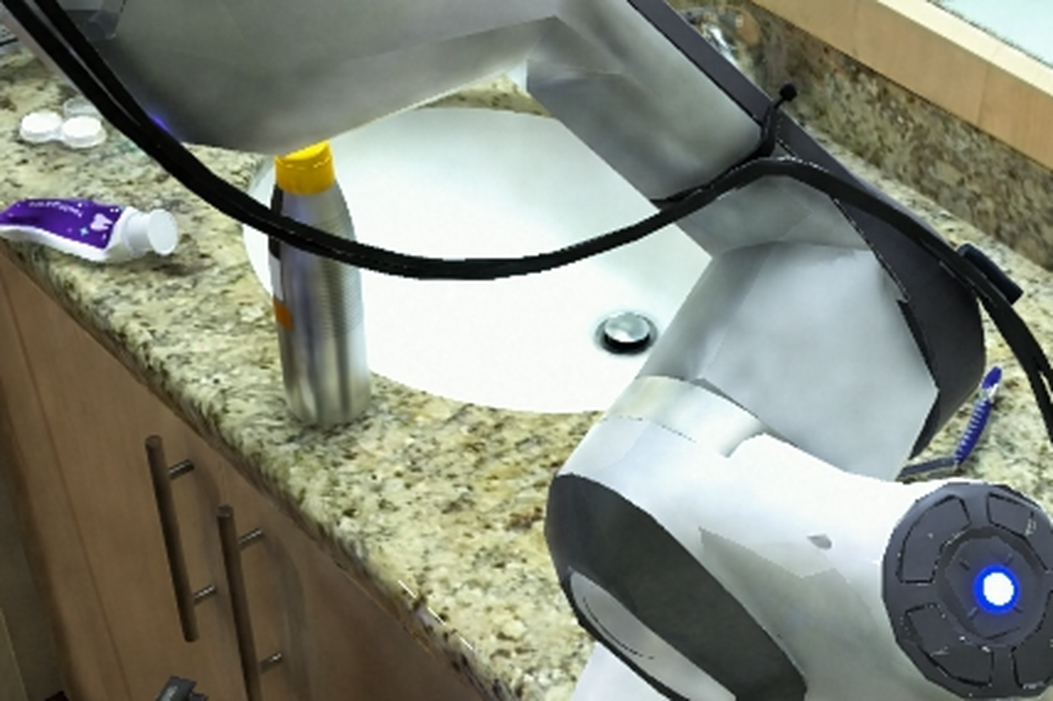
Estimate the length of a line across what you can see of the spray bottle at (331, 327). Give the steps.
Actual span ~ 5.2 cm
Edge pixels: (278, 333), (366, 324)
Span in the image = sqrt((366 - 278)**2 + (333 - 324)**2) = 88 px
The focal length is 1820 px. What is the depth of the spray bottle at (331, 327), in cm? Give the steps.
Depth = focal length * actual span / span in the image = 1820 * 5.2 / 88 = 107.5 cm
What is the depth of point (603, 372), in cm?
144.6
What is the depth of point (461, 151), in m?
1.505
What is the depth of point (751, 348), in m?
0.593
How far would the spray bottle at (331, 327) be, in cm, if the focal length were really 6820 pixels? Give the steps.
Depth = focal length * actual span / span in the image = 6820 * 5.2 / 88 = 403.0 cm
